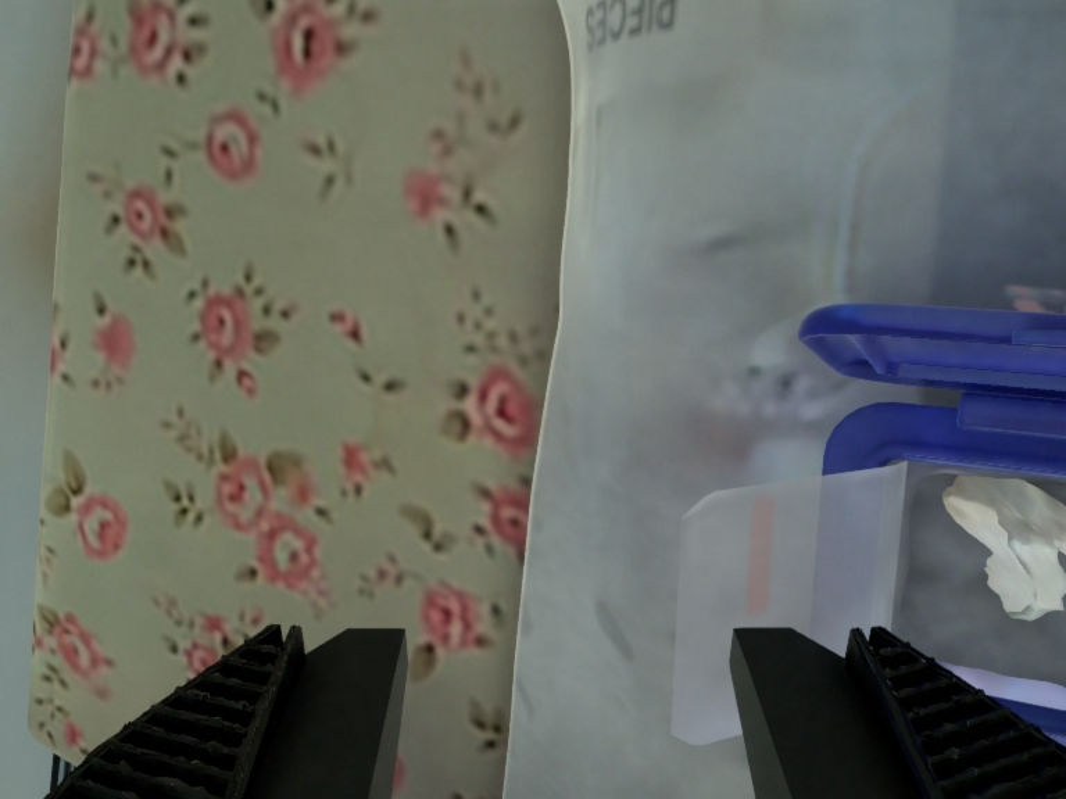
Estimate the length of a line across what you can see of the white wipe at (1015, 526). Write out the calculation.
Physical span ≈ 2.6 cm
Edges: (989, 477), (1061, 610)
Span in pixels = sqrt((1061 - 989)^2 + (610 - 477)^2) = 151 px
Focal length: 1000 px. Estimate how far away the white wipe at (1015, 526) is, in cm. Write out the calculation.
Distance = focal length * physical span / span in pixels = 1000 * 2.6 / 151 = 17.2 cm
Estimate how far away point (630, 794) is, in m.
0.217
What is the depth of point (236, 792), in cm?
11.5
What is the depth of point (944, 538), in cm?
17.5
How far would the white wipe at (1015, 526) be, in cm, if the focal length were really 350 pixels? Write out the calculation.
Distance = focal length * physical span / span in pixels = 350 * 2.6 / 151 = 6.0 cm
